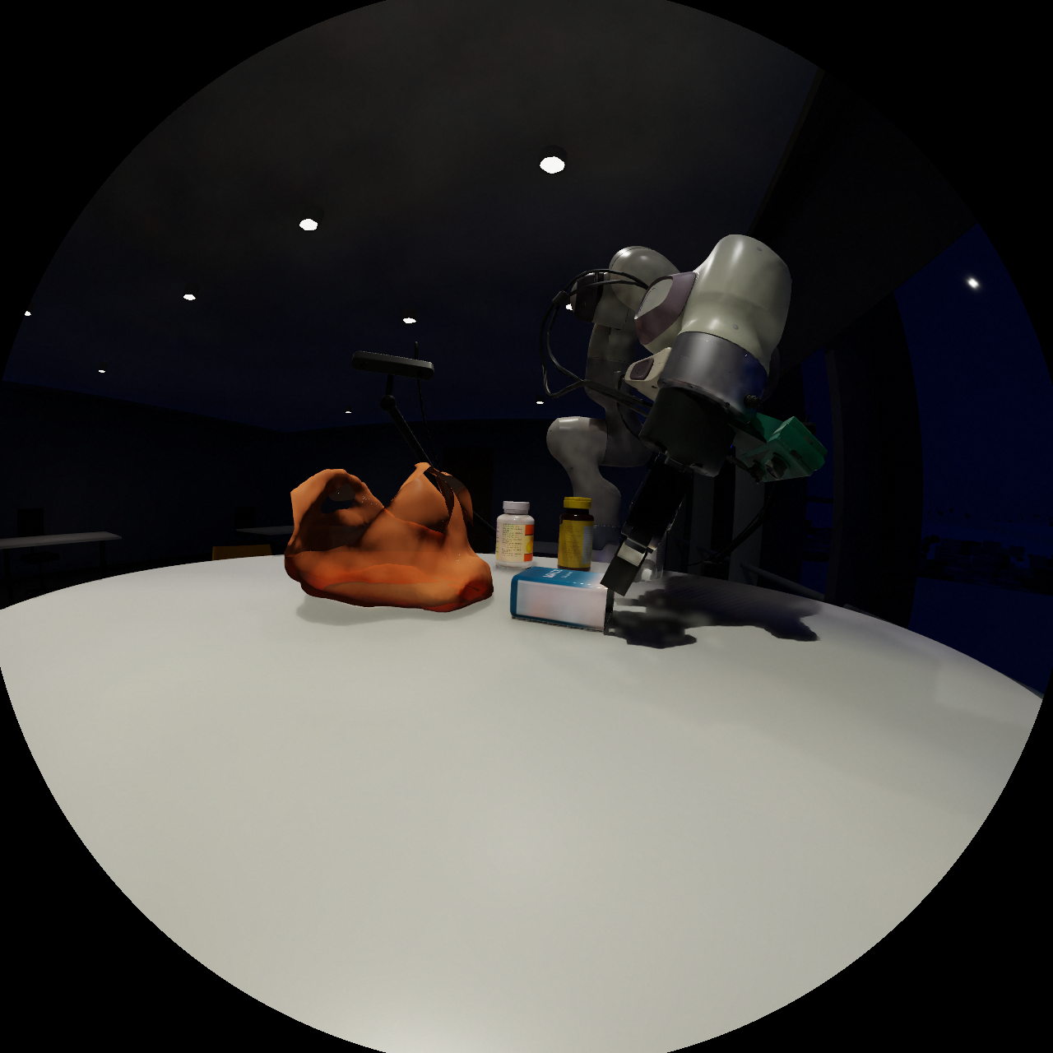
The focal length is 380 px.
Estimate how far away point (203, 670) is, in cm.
15.2
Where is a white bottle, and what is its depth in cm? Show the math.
Pixel: (519, 535)
Edge pixels: (513, 568), (516, 513)
Apparent span = √((516 - 513)² + (568 - 513)²) = 55 px
True span ≈ 7.9 cm
Distance from the camera = focal length · true span / apparent span = 380 · 7.9 / 55 = 54.6 cm
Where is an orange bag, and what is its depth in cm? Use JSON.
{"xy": [352, 540], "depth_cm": 42.2}
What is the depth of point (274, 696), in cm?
15.0
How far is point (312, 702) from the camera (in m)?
0.15
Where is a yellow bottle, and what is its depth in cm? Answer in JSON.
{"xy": [570, 553], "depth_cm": 52.3}
